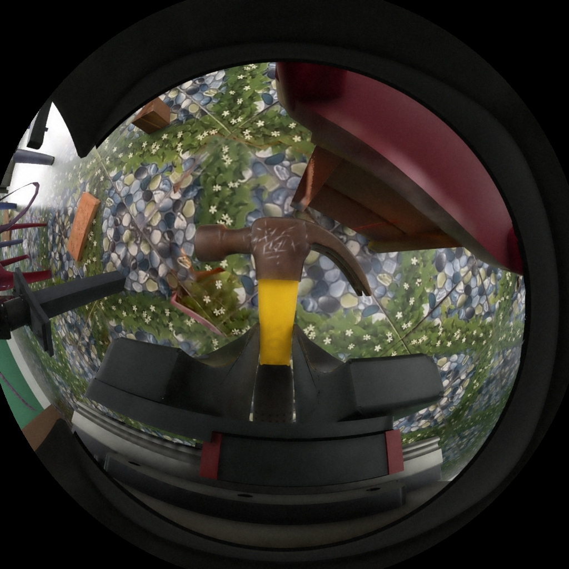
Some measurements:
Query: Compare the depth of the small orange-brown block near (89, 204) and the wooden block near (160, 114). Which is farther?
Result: small orange-brown block
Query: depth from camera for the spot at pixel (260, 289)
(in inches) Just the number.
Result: 5.6
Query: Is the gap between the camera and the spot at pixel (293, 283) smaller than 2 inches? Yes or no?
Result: No
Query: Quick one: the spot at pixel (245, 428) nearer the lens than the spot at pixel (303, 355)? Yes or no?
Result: Yes
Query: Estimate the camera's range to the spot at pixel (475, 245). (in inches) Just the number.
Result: 4.4
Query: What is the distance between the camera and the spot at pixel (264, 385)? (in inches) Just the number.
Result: 5.2
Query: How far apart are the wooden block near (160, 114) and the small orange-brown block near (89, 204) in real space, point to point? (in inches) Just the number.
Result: 16.3
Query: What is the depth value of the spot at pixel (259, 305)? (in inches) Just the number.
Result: 5.6
